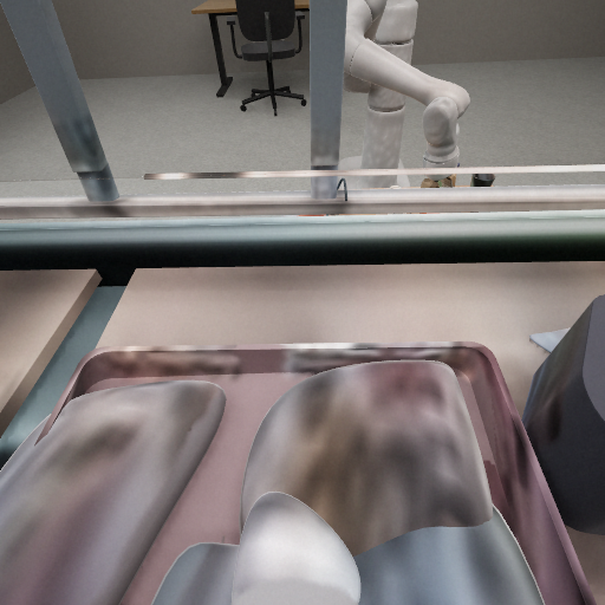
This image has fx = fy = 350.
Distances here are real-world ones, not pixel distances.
The spot at pixel (558,460) and the spot at pixel (416,477): distance? A rough figure will do.
Answer:
0.13 metres
how far away is the spot at pixel (338,273) from the spot at pixel (343,349)
A rough figure will do.
Answer:
0.20 metres
Taking the spot at pixel (558,460) as the reference, how far behind it is the spot at pixel (343,349) in depth? A rough figure will do.
Answer:
0.12 metres
